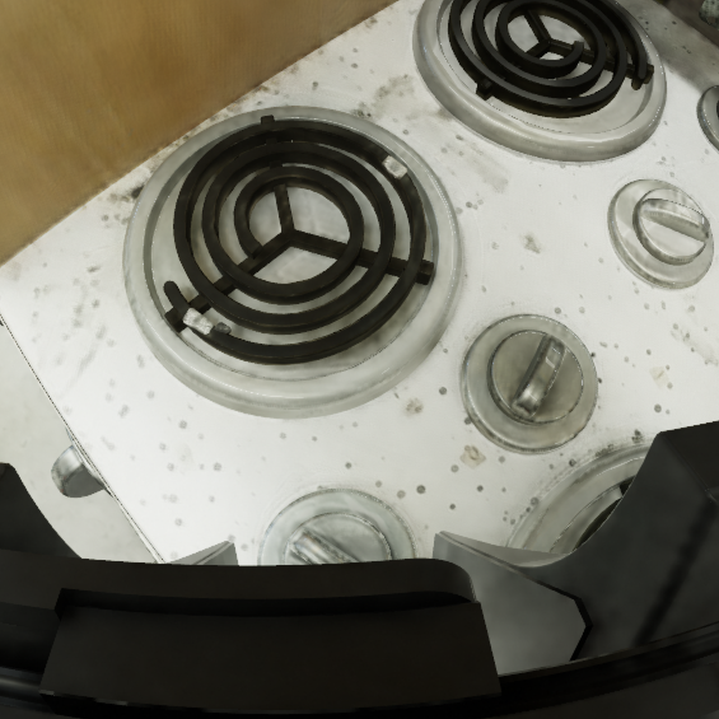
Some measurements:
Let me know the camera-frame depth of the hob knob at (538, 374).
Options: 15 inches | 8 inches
8 inches
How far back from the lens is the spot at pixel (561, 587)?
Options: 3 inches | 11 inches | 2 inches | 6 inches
3 inches
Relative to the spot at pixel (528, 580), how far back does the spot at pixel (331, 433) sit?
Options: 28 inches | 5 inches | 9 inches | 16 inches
5 inches
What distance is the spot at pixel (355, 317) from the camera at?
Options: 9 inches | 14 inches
9 inches
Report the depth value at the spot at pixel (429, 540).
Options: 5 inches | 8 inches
8 inches
